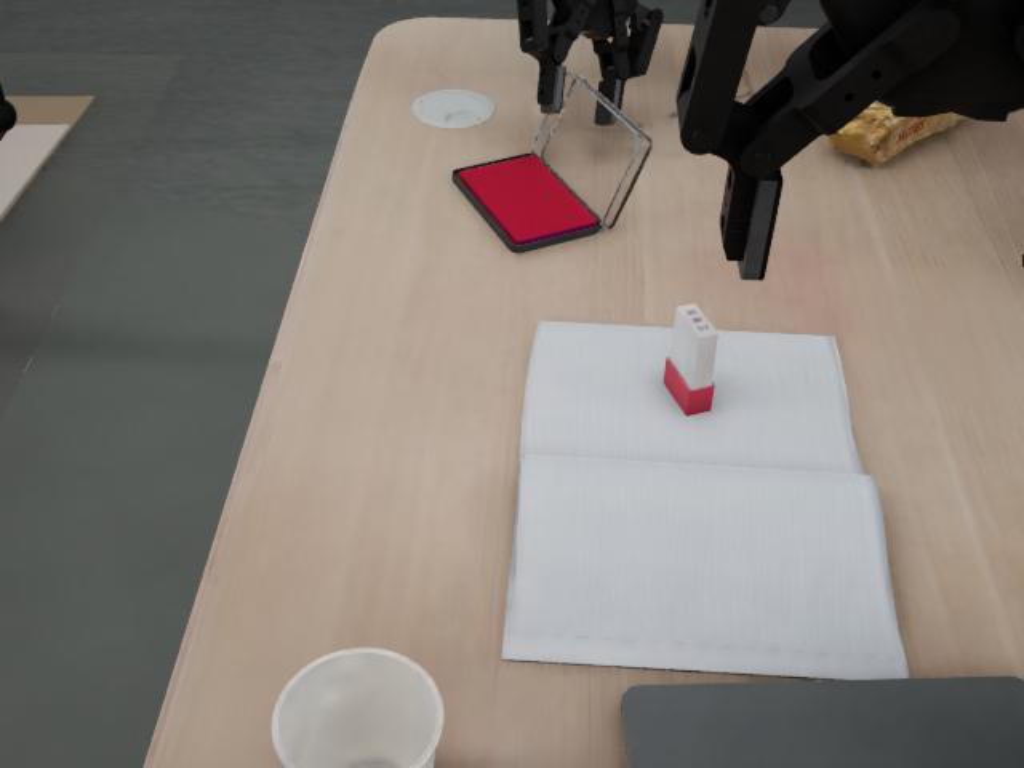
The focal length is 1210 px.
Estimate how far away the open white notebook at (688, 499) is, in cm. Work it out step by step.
Real size ~ 21.2 cm
Endpoints: (516, 489), (881, 511)
Apparent size = sqrt((881 - 516)**2 + (511 - 489)**2) = 366 px
Depth = focal length * real size / apparent size = 1210 * 21.2 / 366 = 70.1 cm
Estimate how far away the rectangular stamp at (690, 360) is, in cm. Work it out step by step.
Real size ~ 7.3 cm
Endpoints: (687, 415), (694, 304)
Apparent size = sqrt((694 - 687)**2 + (415 - 304)**2) = 111 px
Depth = focal length * real size / apparent size = 1210 * 7.3 / 111 = 79.6 cm
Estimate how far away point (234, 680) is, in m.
0.635
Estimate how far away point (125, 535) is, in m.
1.656
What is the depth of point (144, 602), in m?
1.566
